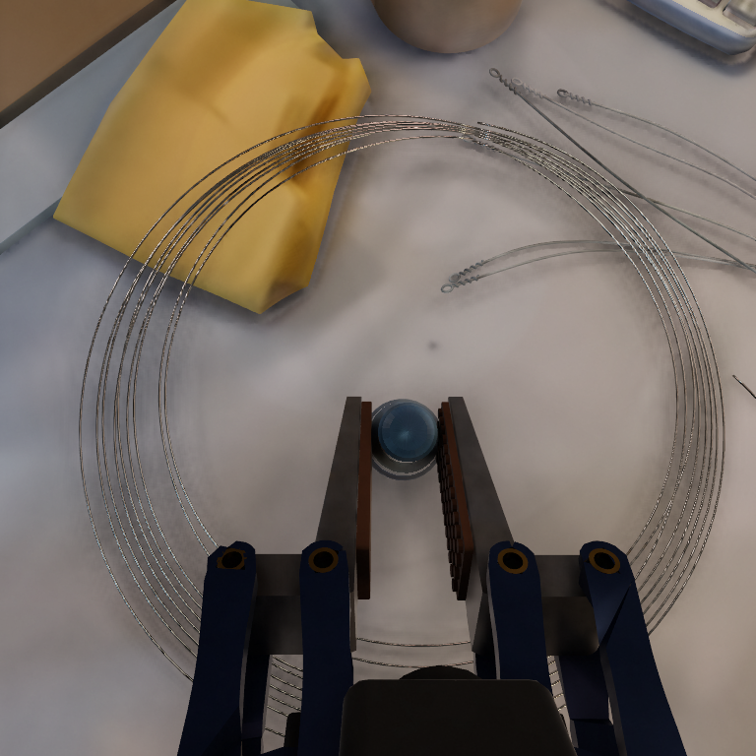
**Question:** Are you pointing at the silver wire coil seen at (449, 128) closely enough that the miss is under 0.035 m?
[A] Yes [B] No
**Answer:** B

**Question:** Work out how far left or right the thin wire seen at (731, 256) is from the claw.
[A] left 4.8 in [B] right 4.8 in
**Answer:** B

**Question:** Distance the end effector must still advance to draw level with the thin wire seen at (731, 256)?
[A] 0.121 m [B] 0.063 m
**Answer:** B

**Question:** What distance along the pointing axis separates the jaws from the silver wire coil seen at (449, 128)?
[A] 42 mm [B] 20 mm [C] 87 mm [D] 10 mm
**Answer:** C

